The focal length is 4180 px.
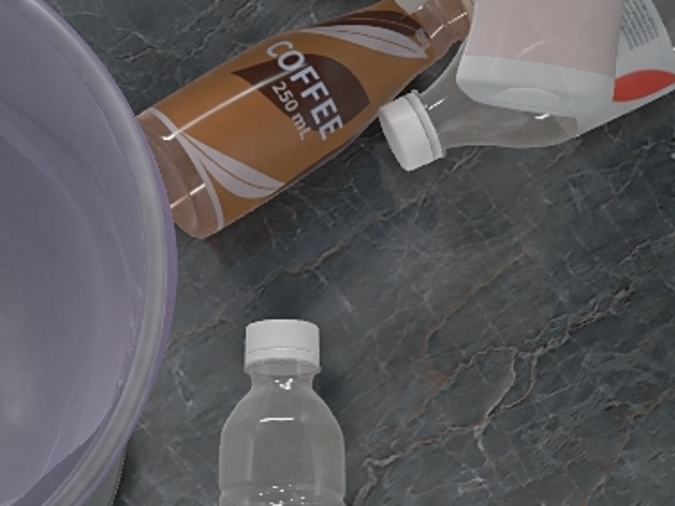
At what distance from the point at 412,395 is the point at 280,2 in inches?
7.17

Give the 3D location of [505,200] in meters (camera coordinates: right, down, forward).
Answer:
(0.072, -0.023, 1.790)

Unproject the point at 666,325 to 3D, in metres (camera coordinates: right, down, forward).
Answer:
(0.140, 0.031, 1.778)

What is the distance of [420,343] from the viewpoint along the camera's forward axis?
1775mm

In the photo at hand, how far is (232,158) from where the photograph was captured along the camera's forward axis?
68.00 inches

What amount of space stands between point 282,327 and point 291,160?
7.0 cm

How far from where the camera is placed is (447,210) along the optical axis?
1789 millimetres

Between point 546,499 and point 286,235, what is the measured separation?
0.520 feet

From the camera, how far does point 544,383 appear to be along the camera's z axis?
5.813 ft

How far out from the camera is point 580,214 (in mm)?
1789

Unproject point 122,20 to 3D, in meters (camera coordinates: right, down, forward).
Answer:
(-0.093, -0.101, 1.806)

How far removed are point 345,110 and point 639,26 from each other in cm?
12.8

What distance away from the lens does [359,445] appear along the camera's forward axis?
1.764 metres

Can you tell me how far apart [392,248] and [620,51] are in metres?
0.132

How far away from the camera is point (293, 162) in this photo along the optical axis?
5.715ft

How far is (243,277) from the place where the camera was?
1.781m

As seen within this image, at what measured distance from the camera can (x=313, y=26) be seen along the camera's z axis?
5.788 ft

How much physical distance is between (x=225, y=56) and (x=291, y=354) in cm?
14.7
